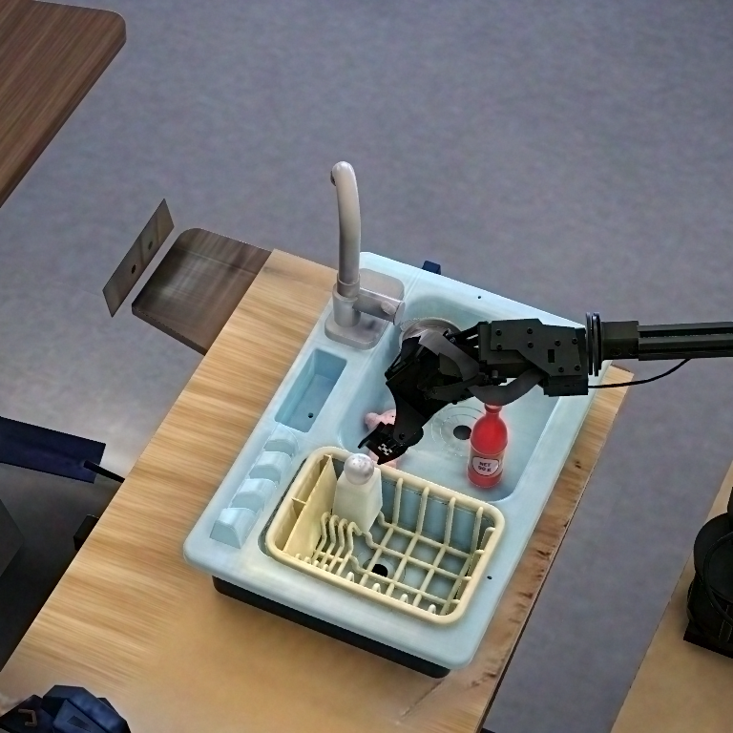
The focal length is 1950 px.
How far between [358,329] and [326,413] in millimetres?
96

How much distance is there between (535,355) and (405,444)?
15.5 centimetres

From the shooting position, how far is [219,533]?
1.68m

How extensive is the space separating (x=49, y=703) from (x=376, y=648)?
28.5cm

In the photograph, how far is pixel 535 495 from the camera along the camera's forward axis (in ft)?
5.65

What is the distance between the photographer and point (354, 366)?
1.81 metres

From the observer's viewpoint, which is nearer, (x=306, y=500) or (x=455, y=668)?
(x=455, y=668)

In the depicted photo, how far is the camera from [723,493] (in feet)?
6.14

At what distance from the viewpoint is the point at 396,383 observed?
1576mm

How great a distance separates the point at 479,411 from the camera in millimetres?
1852

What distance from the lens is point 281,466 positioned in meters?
1.71

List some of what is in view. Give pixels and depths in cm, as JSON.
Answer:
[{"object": "yellow dish rack", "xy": [302, 501], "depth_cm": 170.0}, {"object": "gray faucet spout", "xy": [352, 209], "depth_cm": 172.4}, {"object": "white salt shaker", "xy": [366, 489], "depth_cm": 168.8}]

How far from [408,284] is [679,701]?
46.8 cm

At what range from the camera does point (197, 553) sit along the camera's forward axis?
167.3cm

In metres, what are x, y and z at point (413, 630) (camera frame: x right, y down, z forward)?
(0.039, 0.221, 1.630)

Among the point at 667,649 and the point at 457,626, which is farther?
the point at 667,649

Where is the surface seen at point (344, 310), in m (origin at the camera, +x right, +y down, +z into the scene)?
(-0.021, -0.052, 1.803)
